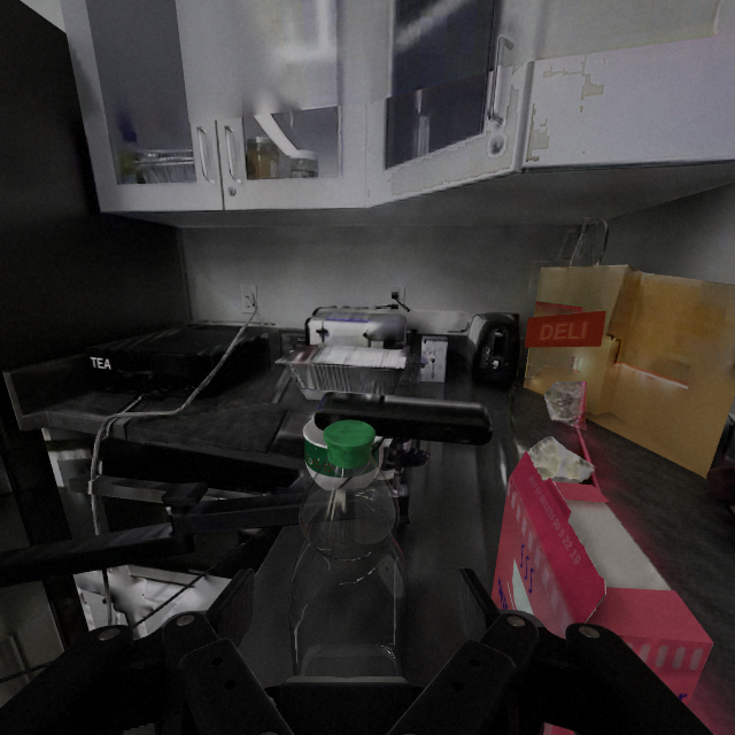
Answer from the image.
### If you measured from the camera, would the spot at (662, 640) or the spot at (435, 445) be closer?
spot at (662, 640)

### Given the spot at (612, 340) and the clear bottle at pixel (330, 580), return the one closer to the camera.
clear bottle at pixel (330, 580)

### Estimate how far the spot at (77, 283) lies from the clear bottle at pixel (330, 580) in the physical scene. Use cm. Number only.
104.9

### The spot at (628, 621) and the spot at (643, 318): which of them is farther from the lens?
spot at (643, 318)

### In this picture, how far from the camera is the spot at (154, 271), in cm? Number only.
113.8

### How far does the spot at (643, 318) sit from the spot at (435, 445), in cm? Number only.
52.1

